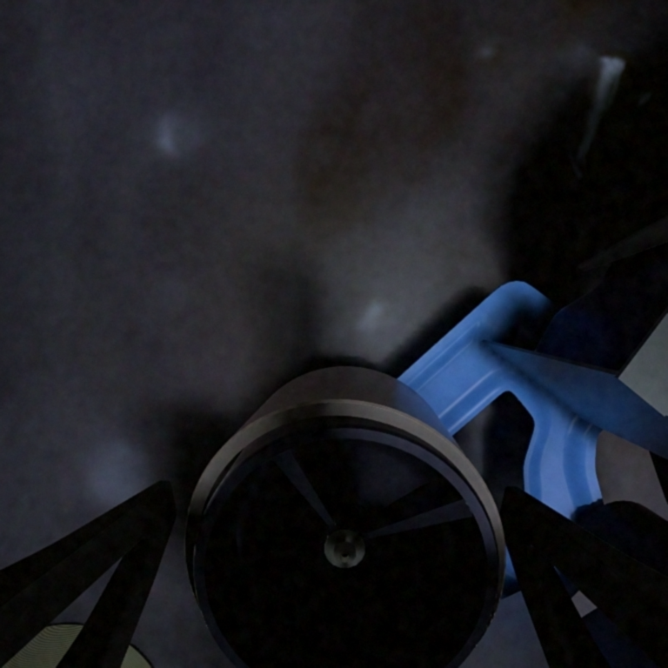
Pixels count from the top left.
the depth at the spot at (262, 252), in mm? Close to 164 mm.
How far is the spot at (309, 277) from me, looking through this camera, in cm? The camera is 16.5 cm from the spot at (309, 277).
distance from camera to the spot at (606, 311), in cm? The spot at (606, 311) sits about 9.4 cm away.
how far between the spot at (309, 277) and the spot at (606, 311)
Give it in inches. 4.5 in or so.
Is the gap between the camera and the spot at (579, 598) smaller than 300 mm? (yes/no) Yes.
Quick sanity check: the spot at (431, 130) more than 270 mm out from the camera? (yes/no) No.
